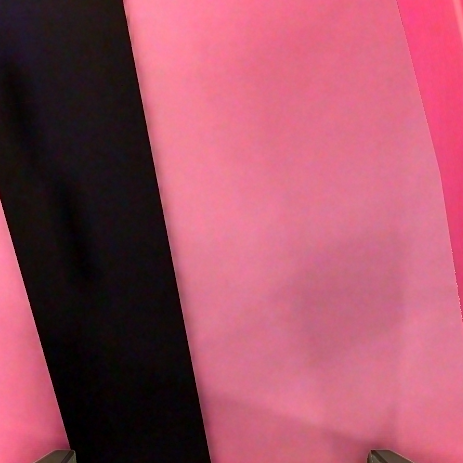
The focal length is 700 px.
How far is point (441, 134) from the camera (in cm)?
7.2
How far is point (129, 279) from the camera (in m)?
0.076
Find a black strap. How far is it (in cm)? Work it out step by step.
Pixel: (101, 313)
Endpoints: (16, 253), (162, 212)
Span in pixels = sqrt((162 - 16)**2 + (253 - 212)**2) = 152 px
Physical span ~ 1.7 cm
Depth = focal length * physical span / span in pixels = 700 * 1.7 / 152 = 7.8 cm
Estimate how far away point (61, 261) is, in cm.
7.5
